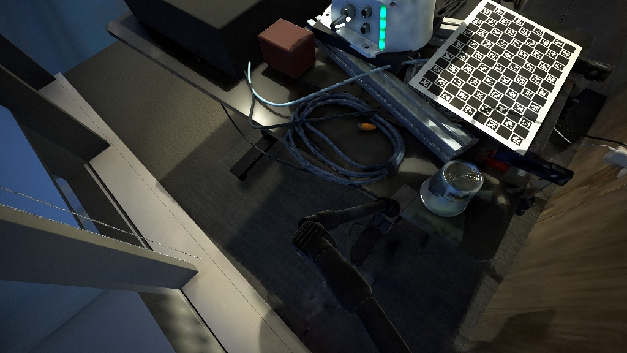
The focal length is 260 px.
The checkerboard calibration board near column 523, row 64 sits 0.451 m from the camera.
The cable coil near column 348, row 100 and the round metal can near column 450, row 190 differ in depth, and the closer of them is the round metal can.
From the look of it, the reddish-brown box near column 286, row 38 is 0.509 m from the camera.
The checkerboard calibration board near column 523, row 64 lies at a distance from the reddish-brown box near column 286, row 38 of about 0.430 m.
From the viewpoint of this photo, the surface at column 400, row 241 is 1.160 m away.
